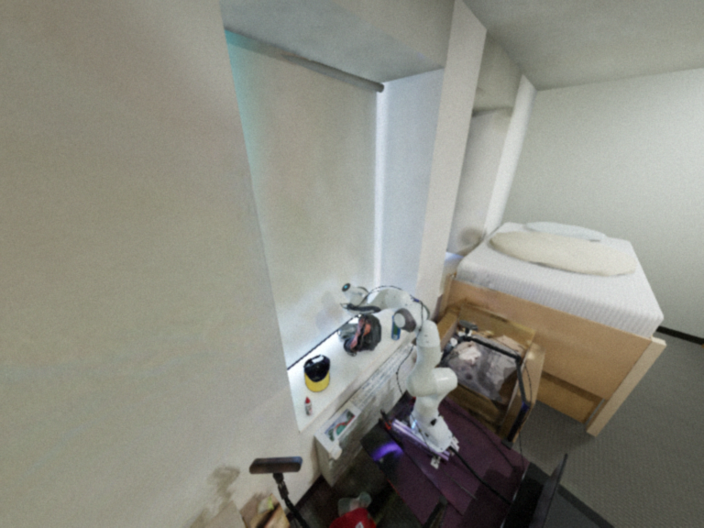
What's the z-distance of the spot at pixel (164, 480) from the camera?
[1] 1361 millimeters [2] 439 millimeters [3] 773 millimeters

3

Answer this for the image: the spot at pixel (478, 299) closer to the camera than the spot at pixel (112, 335)?
[1] No [2] Yes

1

From the camera, how far is the spot at pixel (367, 518)?
[1] 6147 millimeters [2] 1460 millimeters [3] 2357 millimeters [4] 3807 millimeters

2

Give the 3D distance separating the spot at pixel (367, 518) and the spot at pixel (166, 72).
[1] 617 millimeters [2] 958 millimeters [3] 2308 millimeters [4] 1487 millimeters

3

I want to know how far the spot at pixel (434, 501) is from the camera.
[1] 1024 millimeters [2] 6150 millimeters [3] 1861 millimeters [4] 3384 millimeters

1

What distance separates the spot at pixel (166, 72) from the camera?
[1] 846 millimeters [2] 502 millimeters [3] 298 millimeters [4] 1427 millimeters

2

How far away from the viewer does the spot at pixel (164, 228) sit?
[1] 1094 millimeters [2] 578 millimeters

2

